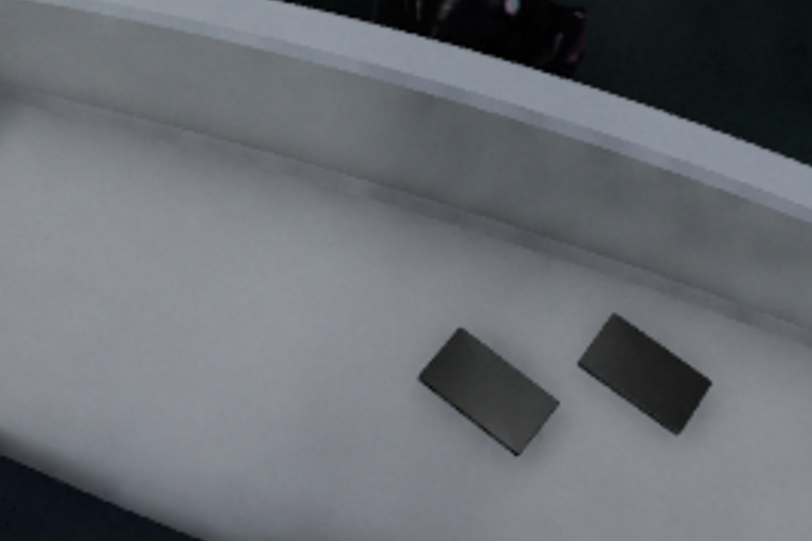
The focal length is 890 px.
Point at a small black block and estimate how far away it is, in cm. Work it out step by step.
Location: (624, 360)
Endpoints: (593, 337), (696, 409)
Apparent span = √((696 - 593)² + (409 - 337)²) = 126 px
True span ≈ 2.8 cm
Distance from the camera = focal length × true span / apparent span = 890 × 2.8 / 126 = 19.8 cm
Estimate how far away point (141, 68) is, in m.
0.187
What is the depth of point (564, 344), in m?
0.201
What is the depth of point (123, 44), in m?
0.179
